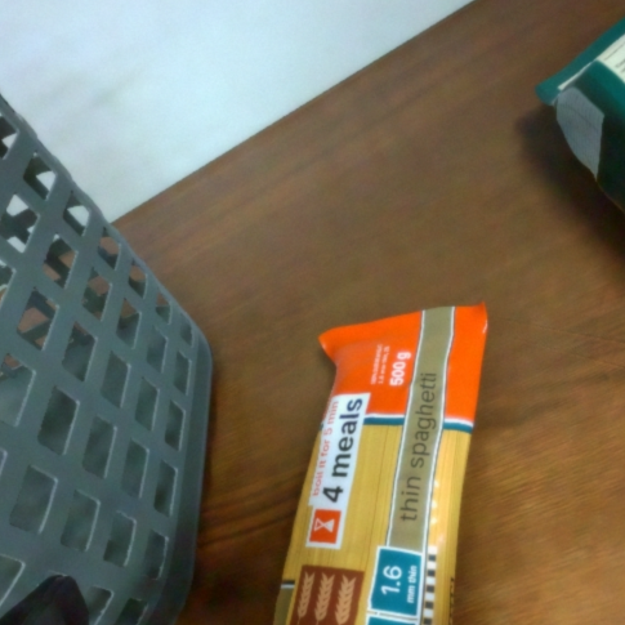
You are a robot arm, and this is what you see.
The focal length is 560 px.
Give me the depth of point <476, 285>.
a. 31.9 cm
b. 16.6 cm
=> a.
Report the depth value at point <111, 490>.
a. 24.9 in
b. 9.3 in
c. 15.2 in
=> b.
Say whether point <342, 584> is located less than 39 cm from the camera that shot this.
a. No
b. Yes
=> b.
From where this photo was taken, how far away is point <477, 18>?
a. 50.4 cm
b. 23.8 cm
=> a.
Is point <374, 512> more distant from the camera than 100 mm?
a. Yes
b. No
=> a.
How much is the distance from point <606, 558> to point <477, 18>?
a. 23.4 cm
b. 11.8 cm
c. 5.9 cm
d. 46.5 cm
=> d.
